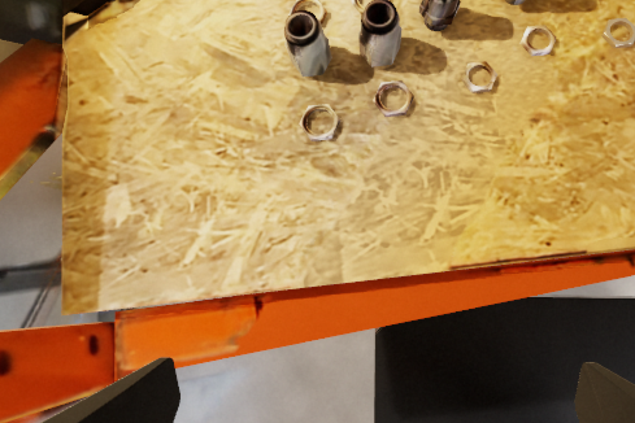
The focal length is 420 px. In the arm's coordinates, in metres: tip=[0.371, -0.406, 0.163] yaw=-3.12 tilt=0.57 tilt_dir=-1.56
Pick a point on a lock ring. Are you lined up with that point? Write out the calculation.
Lock ring: pixel (494, 73)
Where the gripper would land: (375, 319)
Error right in the image ≈ 0.085 m
Error up in the image ≈ 0.171 m
Image right, in the arm's axes = (cos(yaw), sin(yaw)) = (cos(-3.12), sin(-3.12)) = (-1.000, -0.022)
Image up, in the arm's axes = (-sin(yaw), cos(yaw)) = (0.022, -1.000)
Move = error right · image right + error up · image up = 0.085 · (-1.000, -0.022) + 0.171 · (0.022, -1.000) = (-0.081, -0.173) m
Goal = tip + move = (0.371, -0.406) + (-0.081, -0.173) = (0.290, -0.579) m
Length of the move = √((-0.081)² + (-0.173)²) = 0.191 m
Lined up (within 0.02 m)? 0.191 ≥ 0.02, so no
